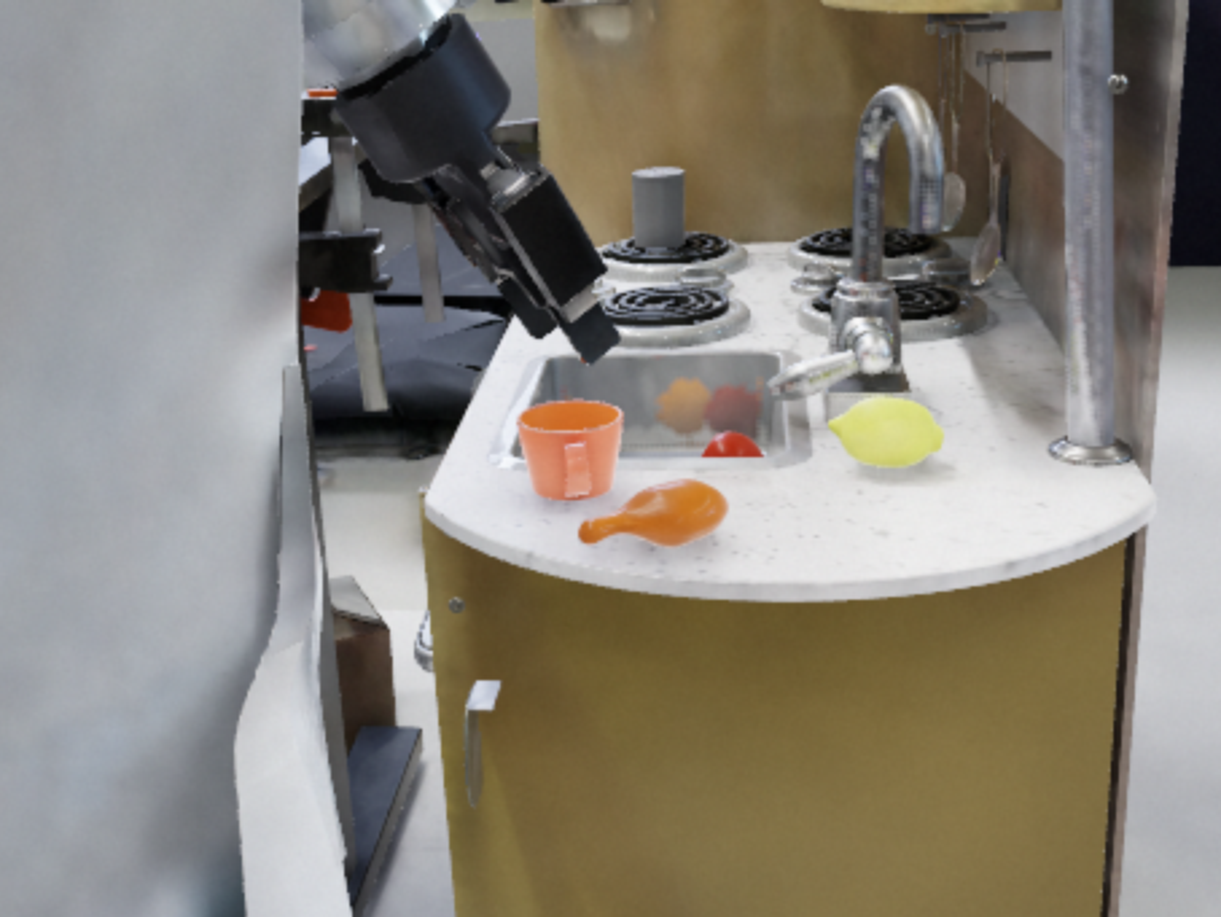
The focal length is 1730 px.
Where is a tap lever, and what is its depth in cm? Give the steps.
Position in the image: (818, 372)
Edge pixels: (766, 384), (892, 341)
Size in pixels = √((892 - 766)² + (384 - 341)²) = 133 px
True size ≈ 7.7 cm
Distance from the camera = focal length × true size / size in pixels = 1730 × 7.7 / 133 = 100.2 cm
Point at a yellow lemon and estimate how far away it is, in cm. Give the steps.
Position in the image: (915, 434)
Edge pixels: (831, 432), (943, 432)
Size in pixels = 943 - 831 = 112 px
True size ≈ 6.0 cm
Distance from the camera = focal length × true size / size in pixels = 1730 × 6.0 / 112 = 92.7 cm
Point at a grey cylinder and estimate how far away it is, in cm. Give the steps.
Position in the image: (652, 192)
Edge pixels: (658, 166), (658, 250)
Size in pixels = 250 - 166 = 84 px
True size ≈ 6.9 cm
Distance from the camera = focal length × true size / size in pixels = 1730 × 6.9 / 84 = 142.1 cm
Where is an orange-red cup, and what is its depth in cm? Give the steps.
Position in the image: (566, 453)
Edge pixels: (522, 450), (618, 450)
Size in pixels = 618 - 522 = 96 px
True size ≈ 5.2 cm
Distance from the camera = focal length × true size / size in pixels = 1730 × 5.2 / 96 = 93.7 cm
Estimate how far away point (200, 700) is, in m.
0.685
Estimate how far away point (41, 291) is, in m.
0.552
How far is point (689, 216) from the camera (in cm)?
153.6
